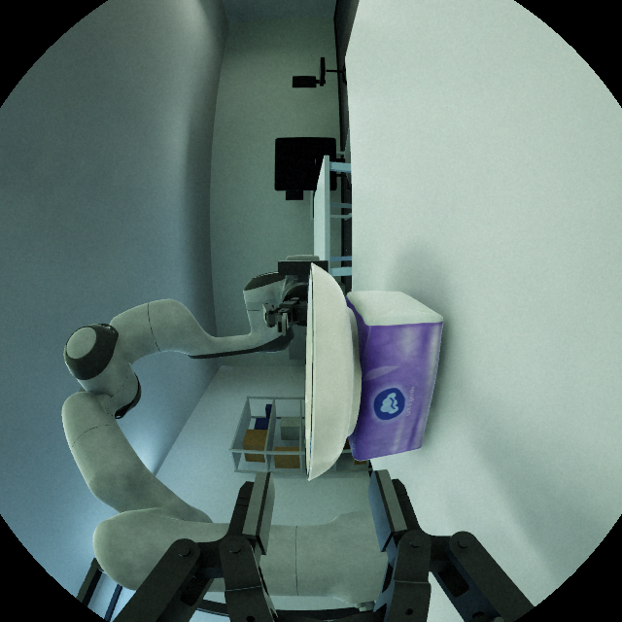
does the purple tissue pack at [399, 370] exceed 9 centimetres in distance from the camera Yes.
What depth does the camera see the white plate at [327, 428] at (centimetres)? Looks like 12.9 centimetres.
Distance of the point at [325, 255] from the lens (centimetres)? Maybe 117.1 centimetres.
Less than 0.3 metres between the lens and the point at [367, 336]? Yes.
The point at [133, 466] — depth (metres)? Its depth is about 0.266 metres.
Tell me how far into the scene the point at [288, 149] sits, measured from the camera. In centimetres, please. The depth is 162.2 centimetres.
